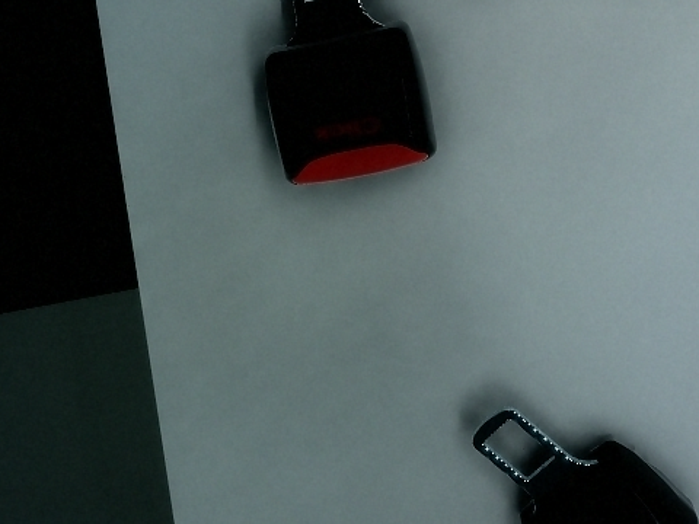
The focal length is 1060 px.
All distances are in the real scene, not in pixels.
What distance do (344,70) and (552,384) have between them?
147 mm

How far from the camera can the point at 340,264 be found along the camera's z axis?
385 mm

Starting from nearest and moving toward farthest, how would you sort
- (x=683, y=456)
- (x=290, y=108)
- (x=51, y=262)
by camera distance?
(x=290, y=108), (x=683, y=456), (x=51, y=262)

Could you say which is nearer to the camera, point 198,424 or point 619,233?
point 619,233

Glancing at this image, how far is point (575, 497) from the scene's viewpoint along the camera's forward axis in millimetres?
389

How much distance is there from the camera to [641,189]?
37.1 centimetres

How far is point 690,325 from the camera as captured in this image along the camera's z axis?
38.8cm

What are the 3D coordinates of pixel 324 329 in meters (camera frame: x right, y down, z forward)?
(-0.010, 0.025, 0.394)

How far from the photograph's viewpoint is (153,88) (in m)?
0.364

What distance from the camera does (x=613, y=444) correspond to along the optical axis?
396 millimetres

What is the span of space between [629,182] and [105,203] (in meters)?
0.454

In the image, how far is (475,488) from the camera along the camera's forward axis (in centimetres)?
41.6

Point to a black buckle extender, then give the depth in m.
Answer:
(325, 79), 0.333 m

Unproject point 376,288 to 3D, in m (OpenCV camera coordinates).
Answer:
(0.010, 0.010, 0.387)

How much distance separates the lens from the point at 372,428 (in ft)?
1.338

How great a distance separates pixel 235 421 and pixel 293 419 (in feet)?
0.075

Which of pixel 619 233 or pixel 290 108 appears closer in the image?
pixel 290 108

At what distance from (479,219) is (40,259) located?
462 mm
